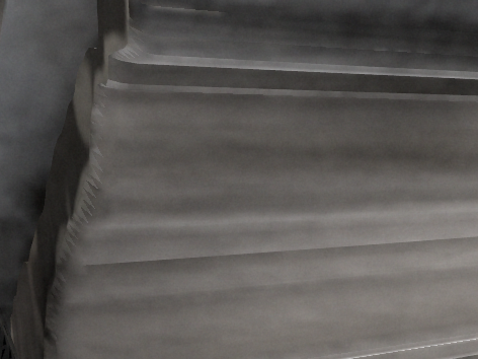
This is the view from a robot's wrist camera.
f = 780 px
pixel (433, 275) camera depth	6.3 inches
pixel (374, 290) from gripper fingertips	1.1 inches
left or right from the jaws to pixel (433, 275)	right
